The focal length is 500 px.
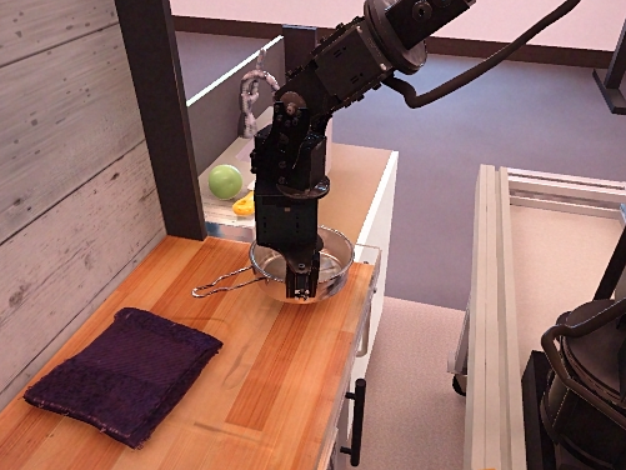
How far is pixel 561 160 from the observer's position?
6.063 ft

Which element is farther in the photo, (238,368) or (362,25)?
(238,368)

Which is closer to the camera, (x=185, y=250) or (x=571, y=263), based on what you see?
(x=185, y=250)

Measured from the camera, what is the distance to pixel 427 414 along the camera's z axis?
3.155ft

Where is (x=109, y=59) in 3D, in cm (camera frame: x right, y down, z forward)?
(-17.6, -15.2, 44.1)

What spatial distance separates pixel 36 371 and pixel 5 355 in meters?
0.04

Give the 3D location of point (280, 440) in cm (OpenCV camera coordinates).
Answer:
(-2.4, 15.1, 36.2)

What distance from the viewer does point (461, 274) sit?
1310mm

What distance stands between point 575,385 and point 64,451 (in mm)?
346

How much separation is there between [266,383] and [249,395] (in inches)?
0.69

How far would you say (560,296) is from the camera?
557mm

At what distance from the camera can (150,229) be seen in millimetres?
542

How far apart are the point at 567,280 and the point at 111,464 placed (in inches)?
20.19

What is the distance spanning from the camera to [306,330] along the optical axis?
0.45m

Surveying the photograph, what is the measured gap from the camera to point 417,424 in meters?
0.94

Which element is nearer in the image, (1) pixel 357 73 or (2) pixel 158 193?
(1) pixel 357 73

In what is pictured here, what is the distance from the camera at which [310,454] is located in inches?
13.88
